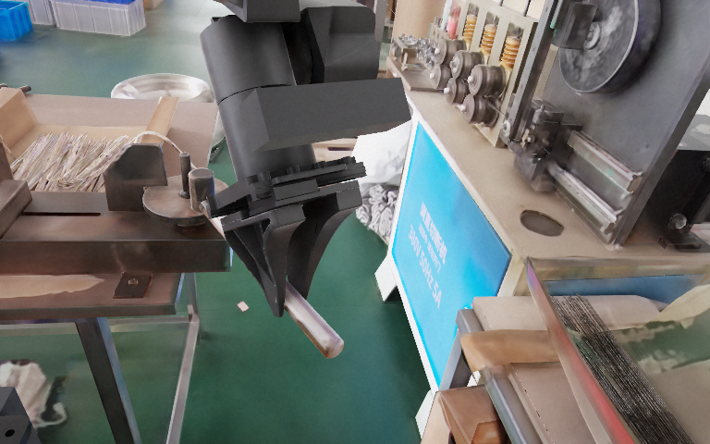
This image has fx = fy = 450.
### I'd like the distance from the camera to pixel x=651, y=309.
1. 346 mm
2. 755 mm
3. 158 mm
2.

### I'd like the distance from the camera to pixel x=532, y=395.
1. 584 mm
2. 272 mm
1.

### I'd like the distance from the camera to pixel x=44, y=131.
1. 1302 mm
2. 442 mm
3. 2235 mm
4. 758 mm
4.

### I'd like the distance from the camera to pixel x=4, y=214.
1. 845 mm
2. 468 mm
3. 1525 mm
2.

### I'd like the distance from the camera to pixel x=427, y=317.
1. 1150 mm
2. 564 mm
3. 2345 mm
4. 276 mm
1.

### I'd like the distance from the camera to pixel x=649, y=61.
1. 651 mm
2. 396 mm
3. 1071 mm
1.

